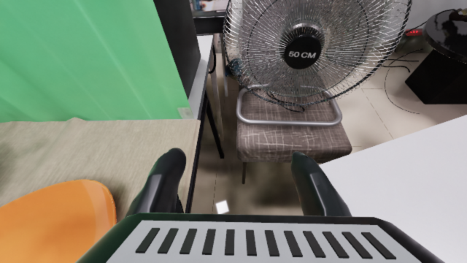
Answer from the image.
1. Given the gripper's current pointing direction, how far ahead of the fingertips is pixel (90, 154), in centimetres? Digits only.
12.8
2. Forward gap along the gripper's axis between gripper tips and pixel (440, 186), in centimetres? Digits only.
5.3
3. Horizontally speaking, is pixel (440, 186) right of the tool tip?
Yes
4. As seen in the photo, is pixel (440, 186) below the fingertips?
Yes
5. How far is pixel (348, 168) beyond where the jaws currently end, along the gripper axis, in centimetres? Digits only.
8.5
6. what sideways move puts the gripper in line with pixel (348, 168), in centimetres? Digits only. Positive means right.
+18.3
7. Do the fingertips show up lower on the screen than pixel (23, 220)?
No
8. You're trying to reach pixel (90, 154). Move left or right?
left
